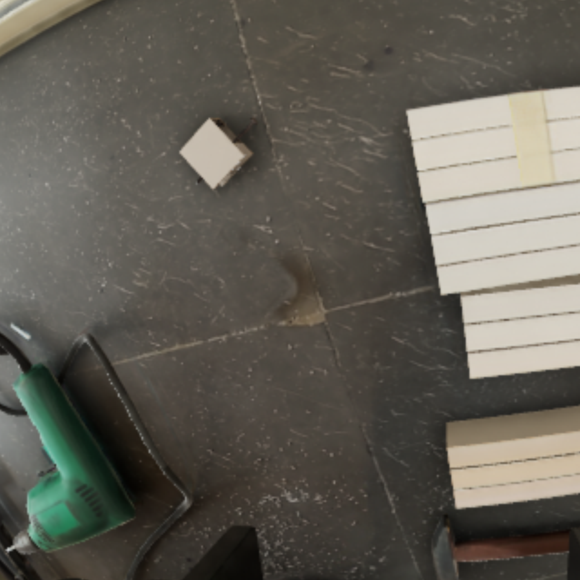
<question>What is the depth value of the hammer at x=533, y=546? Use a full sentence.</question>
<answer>In this image, the depth of the hammer at x=533, y=546 is roughly 44.7 cm.</answer>
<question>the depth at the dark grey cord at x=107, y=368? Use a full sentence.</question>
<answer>In camera coordinates, the dark grey cord at x=107, y=368 has a depth of 43.9 cm.</answer>
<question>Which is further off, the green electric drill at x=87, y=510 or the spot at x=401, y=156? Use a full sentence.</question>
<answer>For the green electric drill at x=87, y=510 versus the spot at x=401, y=156, the deeper object is the green electric drill at x=87, y=510.</answer>
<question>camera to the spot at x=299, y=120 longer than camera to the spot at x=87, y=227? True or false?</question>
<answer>False.</answer>
